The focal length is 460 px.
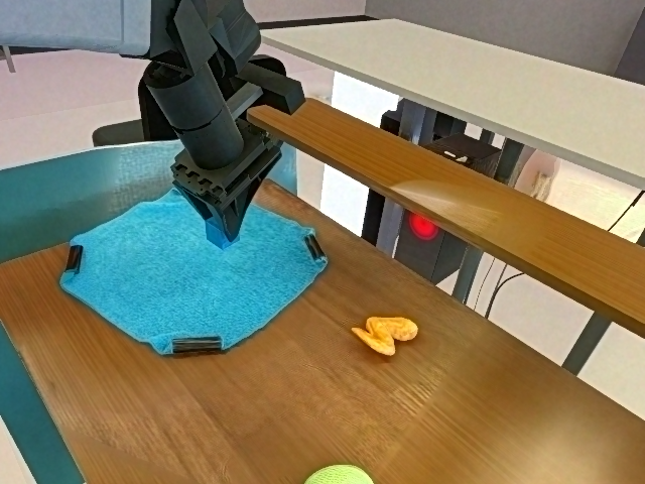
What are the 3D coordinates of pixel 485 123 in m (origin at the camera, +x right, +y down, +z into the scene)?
(0.409, -0.297, 1.153)

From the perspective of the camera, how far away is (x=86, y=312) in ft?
1.65

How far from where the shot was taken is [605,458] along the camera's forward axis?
0.42m

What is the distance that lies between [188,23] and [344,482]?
14.14 inches

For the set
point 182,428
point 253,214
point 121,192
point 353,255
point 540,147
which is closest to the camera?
point 182,428

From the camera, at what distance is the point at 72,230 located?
0.71 metres

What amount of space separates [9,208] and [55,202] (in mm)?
58

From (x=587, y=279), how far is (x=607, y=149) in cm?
78.6

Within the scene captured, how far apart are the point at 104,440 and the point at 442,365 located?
33.0 centimetres

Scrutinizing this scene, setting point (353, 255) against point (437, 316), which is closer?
point (437, 316)

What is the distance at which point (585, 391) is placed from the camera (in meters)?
0.48

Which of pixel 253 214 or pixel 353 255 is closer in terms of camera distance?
pixel 353 255

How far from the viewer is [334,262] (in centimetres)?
61.5

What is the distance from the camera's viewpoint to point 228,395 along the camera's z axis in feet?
1.42

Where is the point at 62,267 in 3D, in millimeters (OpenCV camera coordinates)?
(-315, 31, 557)

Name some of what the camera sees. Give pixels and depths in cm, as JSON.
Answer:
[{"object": "blue cloth", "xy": [141, 252], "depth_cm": 59.1}, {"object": "chicken wing", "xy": [382, 343], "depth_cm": 48.0}]

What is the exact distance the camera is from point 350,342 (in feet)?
1.65

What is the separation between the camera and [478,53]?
174.3 centimetres
